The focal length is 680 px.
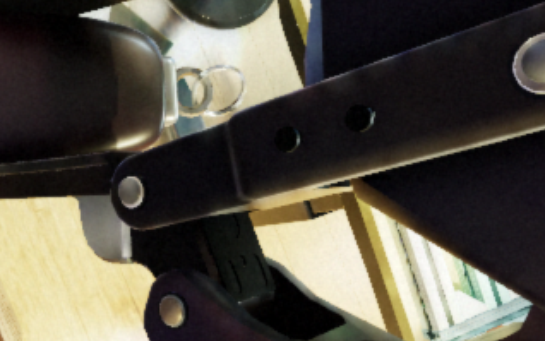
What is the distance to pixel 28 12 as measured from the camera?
0.14 m

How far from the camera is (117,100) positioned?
0.462ft

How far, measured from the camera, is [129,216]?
0.342 ft

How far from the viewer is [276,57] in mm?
1833

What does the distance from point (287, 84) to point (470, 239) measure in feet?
5.80

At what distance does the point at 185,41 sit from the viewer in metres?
1.74

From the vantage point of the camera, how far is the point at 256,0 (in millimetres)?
1792

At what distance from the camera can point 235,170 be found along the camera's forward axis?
0.301ft

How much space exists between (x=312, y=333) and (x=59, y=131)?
0.07 meters

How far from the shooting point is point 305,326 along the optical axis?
11.4cm

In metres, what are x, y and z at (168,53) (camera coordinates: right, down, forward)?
(-0.264, -0.290, 1.720)

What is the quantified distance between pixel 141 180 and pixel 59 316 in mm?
1546

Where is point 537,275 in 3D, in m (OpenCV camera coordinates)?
(0.028, 0.012, 0.079)

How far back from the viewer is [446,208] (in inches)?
3.33

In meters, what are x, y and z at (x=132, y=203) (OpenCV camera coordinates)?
(-0.021, 0.005, 0.102)
